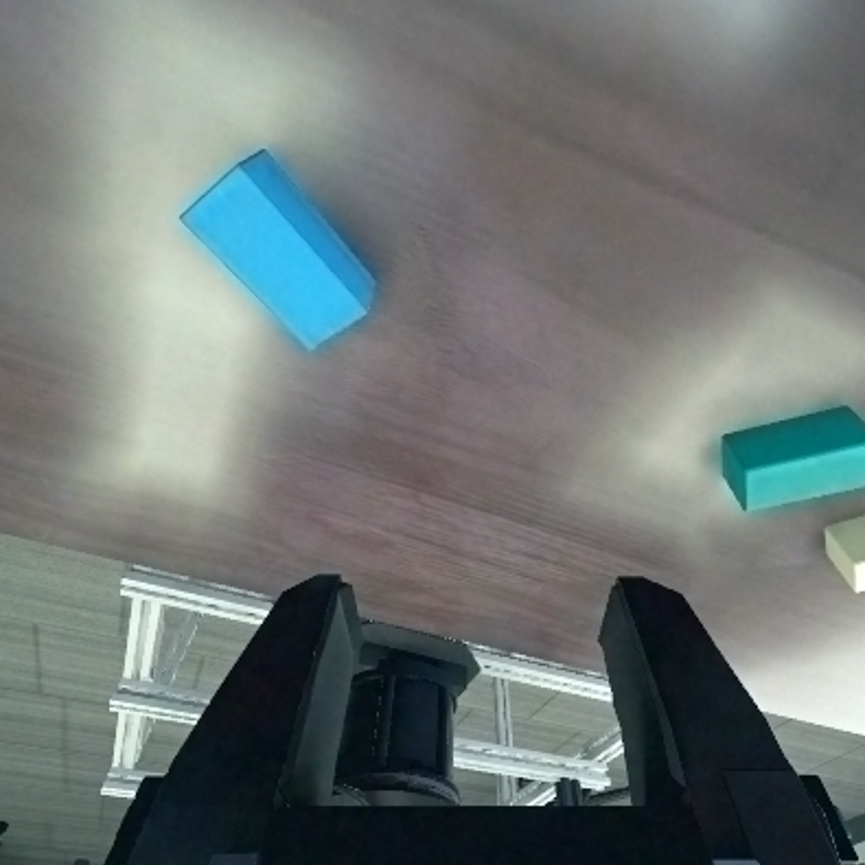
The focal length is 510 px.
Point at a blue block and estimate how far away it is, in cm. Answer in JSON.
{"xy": [250, 237], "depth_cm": 16.7}
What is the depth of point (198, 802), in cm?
6.6
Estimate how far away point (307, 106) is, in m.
0.170
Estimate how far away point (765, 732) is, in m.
0.072
